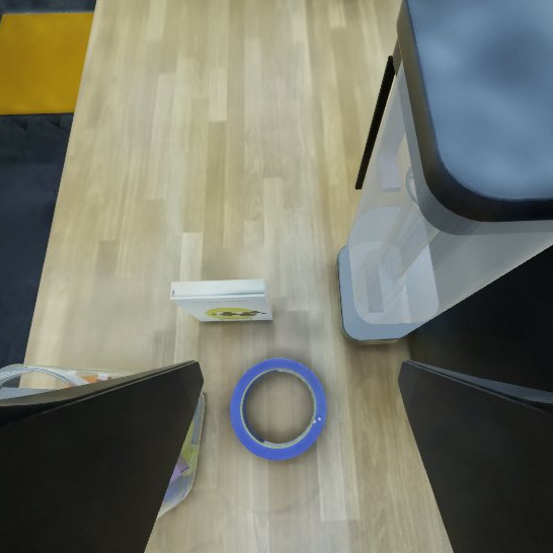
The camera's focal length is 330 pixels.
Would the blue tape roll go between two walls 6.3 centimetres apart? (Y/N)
N

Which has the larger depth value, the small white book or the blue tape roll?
The blue tape roll

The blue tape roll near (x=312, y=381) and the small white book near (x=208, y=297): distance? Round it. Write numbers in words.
Fourteen centimetres

